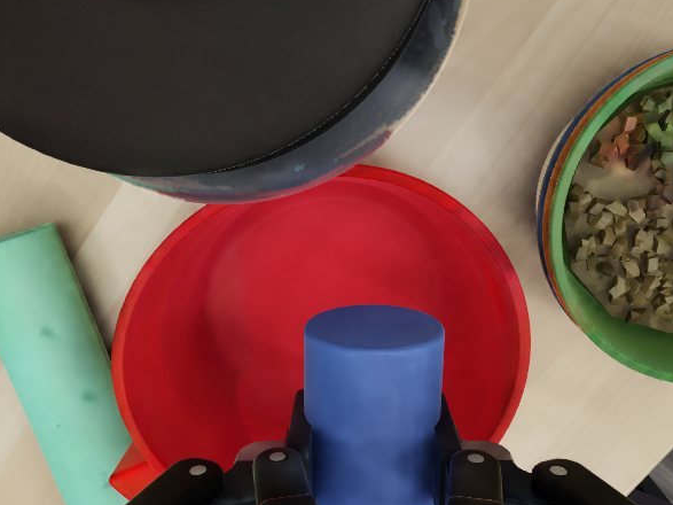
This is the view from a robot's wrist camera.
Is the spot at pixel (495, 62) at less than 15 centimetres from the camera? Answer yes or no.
no
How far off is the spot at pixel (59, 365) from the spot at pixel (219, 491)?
150 millimetres
